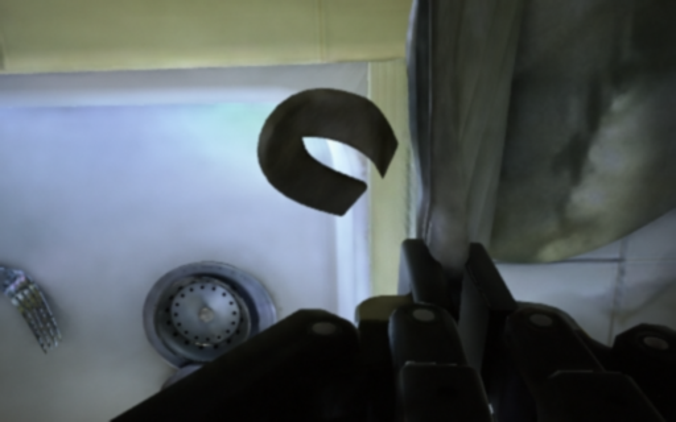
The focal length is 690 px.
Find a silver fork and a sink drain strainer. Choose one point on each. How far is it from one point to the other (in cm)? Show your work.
Silver fork: pixel (15, 285), depth ~ 57.7 cm
Sink drain strainer: pixel (180, 325), depth ~ 60.7 cm
Difference in the image plane ~ 13.8 cm
Depth difference = 60.7 - 57.7 = 3.0 cm
Total distance = sqrt(difference in the image plane**2 + depth difference**2) = sqrt(13.8**2 + 3.0**2) = 14.1 cm
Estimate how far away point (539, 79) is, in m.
0.31
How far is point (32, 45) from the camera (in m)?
0.33
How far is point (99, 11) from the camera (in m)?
0.32
